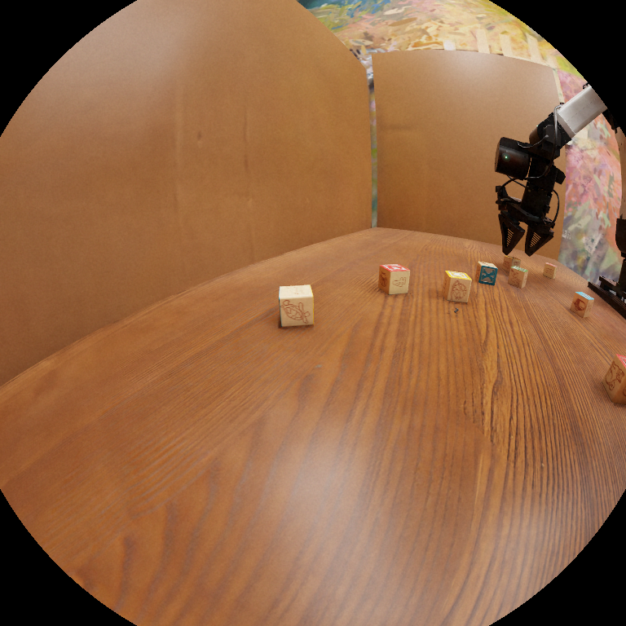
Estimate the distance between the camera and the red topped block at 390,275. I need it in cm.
27.7

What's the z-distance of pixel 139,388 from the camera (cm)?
14.3

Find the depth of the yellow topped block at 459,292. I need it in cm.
26.0

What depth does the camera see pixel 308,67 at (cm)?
40.7

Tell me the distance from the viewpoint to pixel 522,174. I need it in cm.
27.4

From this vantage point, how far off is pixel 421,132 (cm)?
73.2

